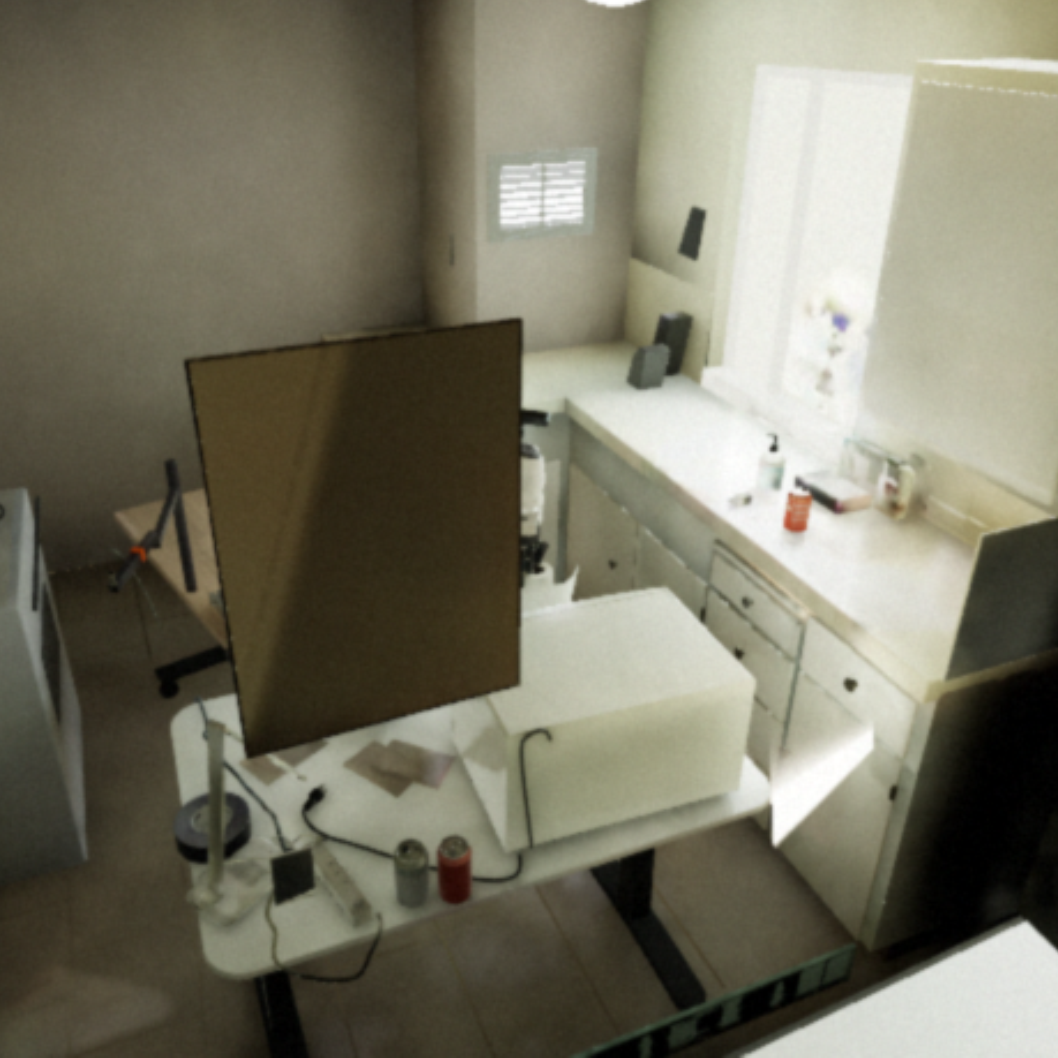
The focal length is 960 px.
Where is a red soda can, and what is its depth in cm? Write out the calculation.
Position in the image: (448, 867)
Edge pixels: (454, 834), (454, 903)
Apparent size = 903 − 834 = 69 px
Physical size ≈ 12.8 cm
Distance = focal length × physical size / apparent size = 960 × 12.8 / 69 = 178.1 cm
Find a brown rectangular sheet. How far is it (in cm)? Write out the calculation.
Position in the image: (402, 761)
Edge pixels: (383, 753), (446, 773)
Apparent size = √((446 − 383)² + (773 − 753)²) = 66 px
Physical size ≈ 15.6 cm
Distance = focal length × physical size / apparent size = 960 × 15.6 / 66 = 226.9 cm
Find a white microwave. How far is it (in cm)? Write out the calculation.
Position in the image: (683, 692)
Edge pixels: (456, 748), (746, 669)
Apparent size = √((746 − 456)² + (748 − 669)²) = 301 px
Physical size ≈ 64.5 cm
Distance = focal length × physical size / apparent size = 960 × 64.5 / 301 = 205.7 cm
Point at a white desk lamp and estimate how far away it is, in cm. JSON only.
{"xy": [231, 902], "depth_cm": 180.8}
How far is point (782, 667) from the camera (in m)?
2.646
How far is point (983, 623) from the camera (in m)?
2.049
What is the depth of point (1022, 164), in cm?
194.5
